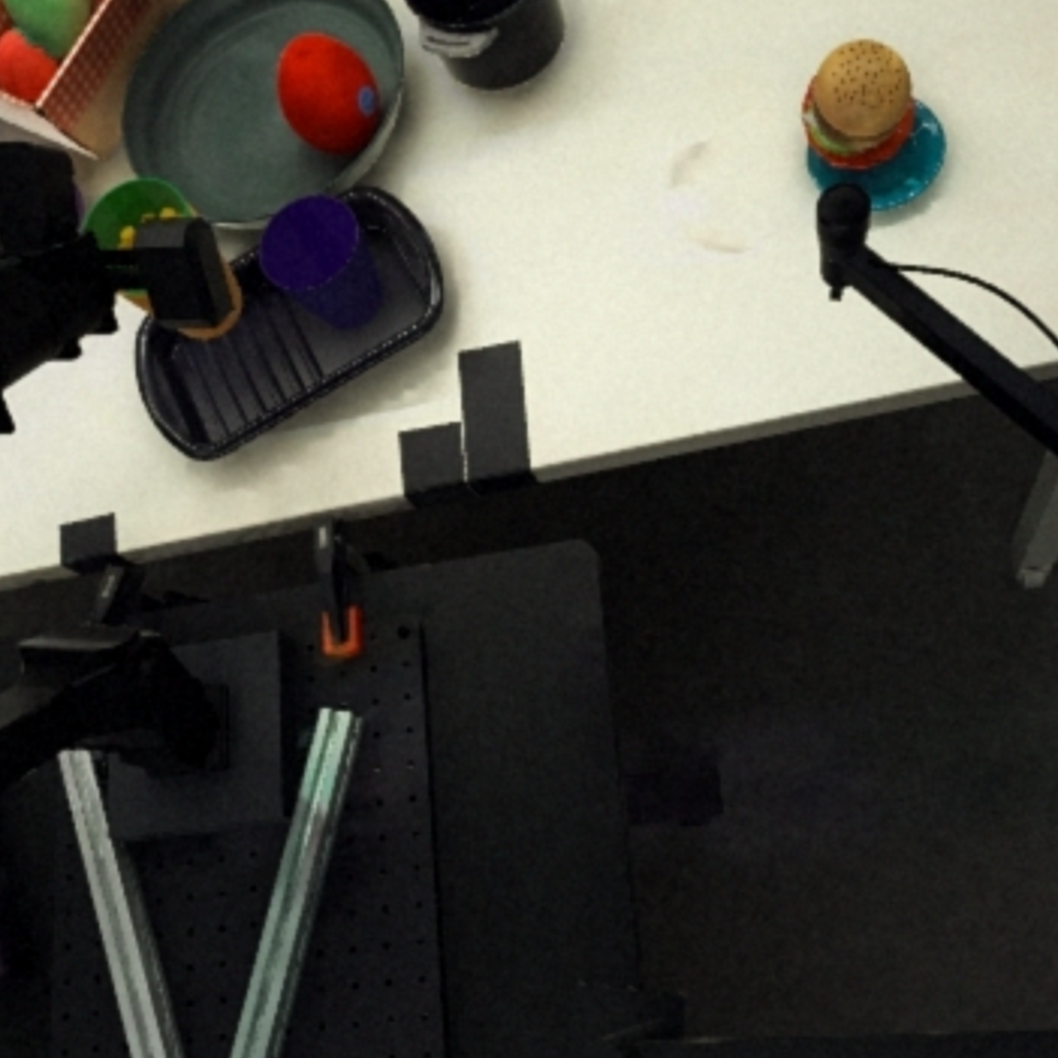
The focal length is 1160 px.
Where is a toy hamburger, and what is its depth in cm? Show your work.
Location: (842, 97)
Edges: (802, 103), (912, 103)
Size in the image = 912 - 802 = 110 px
True size ~ 8.2 cm
Depth = focal length * true size / size in the image = 1160 * 8.2 / 110 = 86.5 cm
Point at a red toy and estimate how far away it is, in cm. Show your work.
Location: (327, 119)
Edges: (278, 93), (376, 93)
Size in the image = 376 - 278 = 98 px
True size ~ 7.5 cm
Depth = focal length * true size / size in the image = 1160 * 7.5 / 98 = 88.8 cm
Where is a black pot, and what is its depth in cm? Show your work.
Location: (477, 7)
Edges: (412, 12), (562, 12)
Size in the image = 562 - 412 = 150 px
True size ~ 11.7 cm
Depth = focal length * true size / size in the image = 1160 * 11.7 / 150 = 90.5 cm
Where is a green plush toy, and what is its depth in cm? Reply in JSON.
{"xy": [58, 7], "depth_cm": 100.7}
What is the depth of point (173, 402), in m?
0.911
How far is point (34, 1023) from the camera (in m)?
0.876
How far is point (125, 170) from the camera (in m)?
1.007
